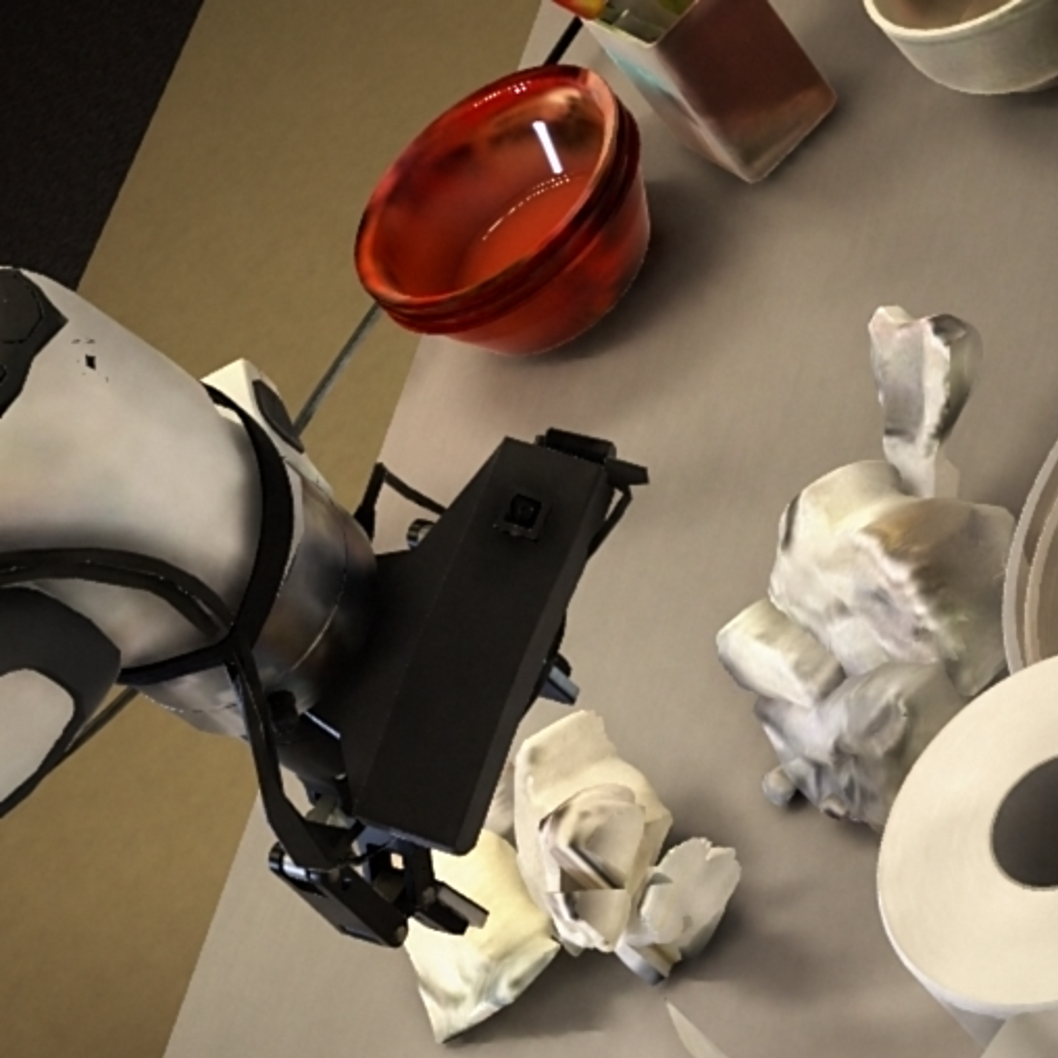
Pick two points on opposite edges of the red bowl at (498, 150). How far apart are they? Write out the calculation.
Real size: about 15.7 cm
Edges: (368, 293), (610, 87)
Apparent size = sqrt((610 - 368)^2 + (293 - 87)^2) = 318 px
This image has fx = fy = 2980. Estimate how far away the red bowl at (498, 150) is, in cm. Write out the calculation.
Depth = focal length * real size / apparent size = 2980 * 15.7 / 318 = 147.1 cm
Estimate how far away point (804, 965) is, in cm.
116.8
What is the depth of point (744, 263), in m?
1.453
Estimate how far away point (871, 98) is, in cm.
147.3
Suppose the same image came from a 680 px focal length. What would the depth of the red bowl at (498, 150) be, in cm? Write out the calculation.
Depth = focal length * real size / apparent size = 680 * 15.7 / 318 = 33.6 cm
